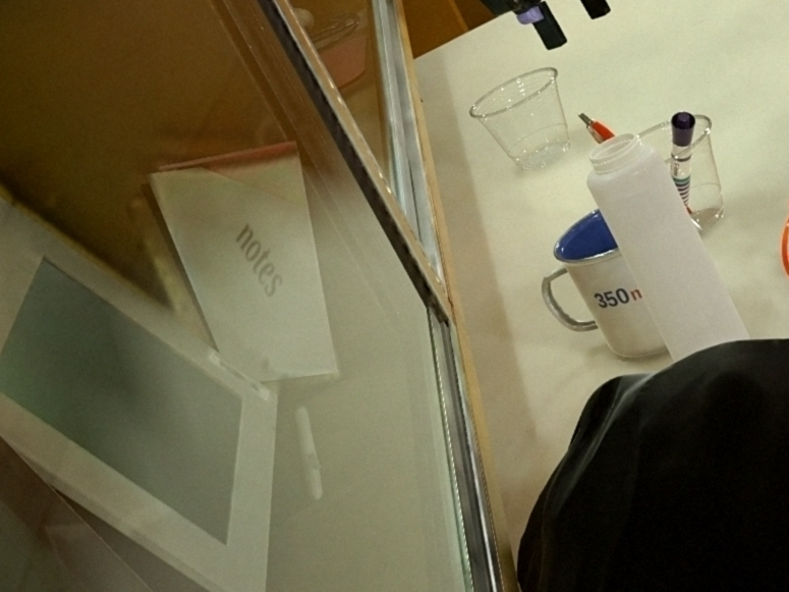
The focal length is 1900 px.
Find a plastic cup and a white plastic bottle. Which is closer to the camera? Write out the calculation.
Plastic cup: at (539, 113), depth ≈ 182.7 cm
White plastic bottle: at (643, 207), depth ≈ 123.3 cm
Depths: 123.3 < 182.7
Closer: white plastic bottle
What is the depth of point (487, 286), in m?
1.625
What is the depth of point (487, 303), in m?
1.590
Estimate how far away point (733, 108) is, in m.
1.748
